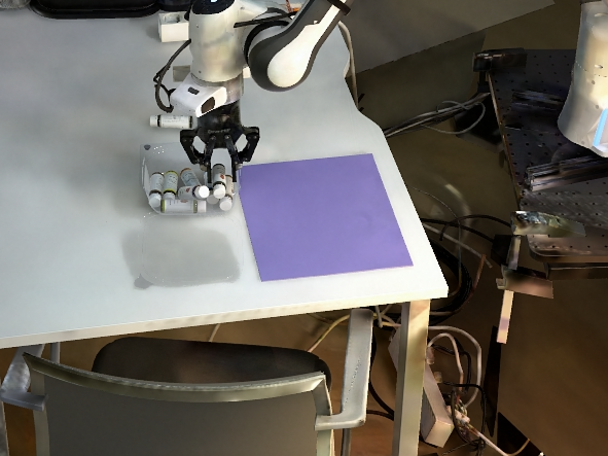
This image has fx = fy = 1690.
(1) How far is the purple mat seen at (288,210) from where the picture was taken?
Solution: Roughly 2.93 meters
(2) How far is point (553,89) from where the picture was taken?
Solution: Roughly 3.21 meters
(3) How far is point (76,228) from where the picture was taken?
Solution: Roughly 2.89 meters
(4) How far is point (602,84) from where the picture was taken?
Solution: Roughly 2.91 meters
